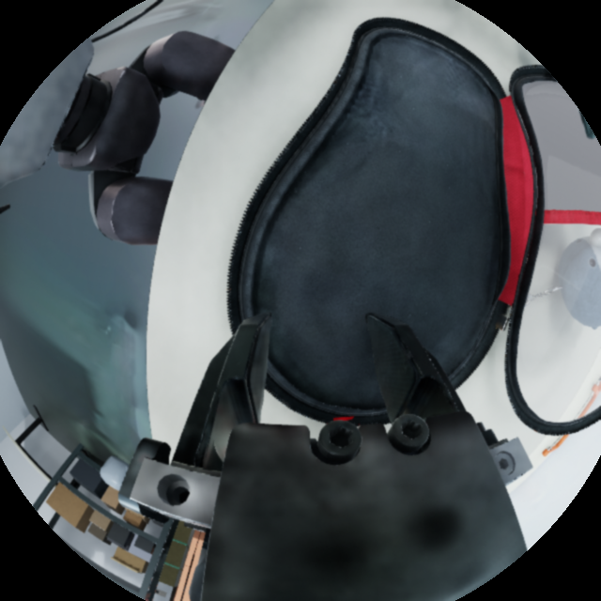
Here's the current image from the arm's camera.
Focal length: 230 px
### Report the depth value at the spot at pixel (292, 207). No need to be exact. Reply in plain English.
As far as I can tell, the spot at pixel (292, 207) is 0.11 metres from the camera.

### Does the camera see the spot at pixel (106, 130) from a shorter distance than the spot at pixel (488, 183)?
No

### what is distance of the spot at pixel (391, 257) to the camera
No need to be exact. Reply in plain English.
Measured from the camera, the spot at pixel (391, 257) is 0.12 metres away.

### What distance separates the spot at pixel (179, 206) from the camera? No need to be exact. Reply in plain English.
The depth of the spot at pixel (179, 206) is 0.12 metres.

